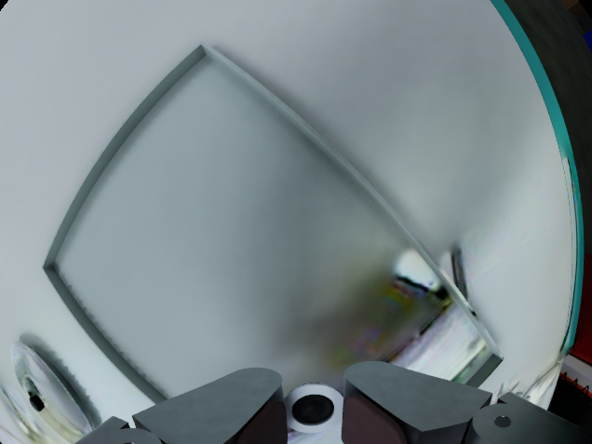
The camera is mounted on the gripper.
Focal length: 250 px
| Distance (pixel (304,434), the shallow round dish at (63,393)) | 22.7 cm |
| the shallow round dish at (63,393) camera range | 12.3 cm |
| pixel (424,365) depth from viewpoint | 12.5 cm |
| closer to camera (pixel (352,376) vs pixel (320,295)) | Pixel (352,376) |
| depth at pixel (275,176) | 12.1 cm |
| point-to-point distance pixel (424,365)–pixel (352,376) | 8.5 cm |
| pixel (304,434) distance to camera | 12.6 cm |
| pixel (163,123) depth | 12.0 cm |
